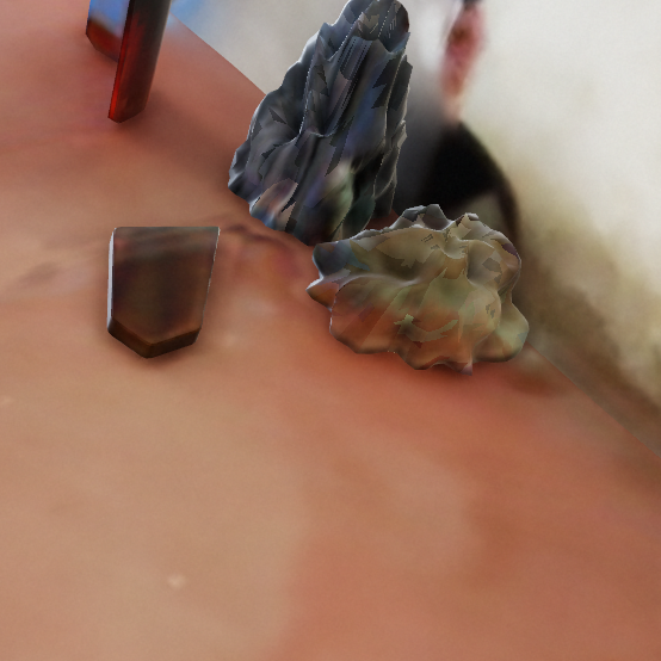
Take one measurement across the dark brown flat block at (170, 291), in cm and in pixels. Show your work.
Real size: about 4.3 cm
Edge pixels: (108, 290), (207, 293)
Apparent size = sqrt((207 - 108)^2 + (293 - 290)^2) = 99 px
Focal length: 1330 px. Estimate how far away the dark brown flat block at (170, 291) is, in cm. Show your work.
Depth = focal length * real size / apparent size = 1330 * 4.3 / 99 = 57.8 cm
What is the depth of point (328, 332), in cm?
57.8
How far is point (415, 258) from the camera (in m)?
0.589
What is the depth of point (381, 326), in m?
0.573
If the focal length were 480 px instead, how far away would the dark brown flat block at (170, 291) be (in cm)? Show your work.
Depth = focal length * real size / apparent size = 480 * 4.3 / 99 = 20.8 cm
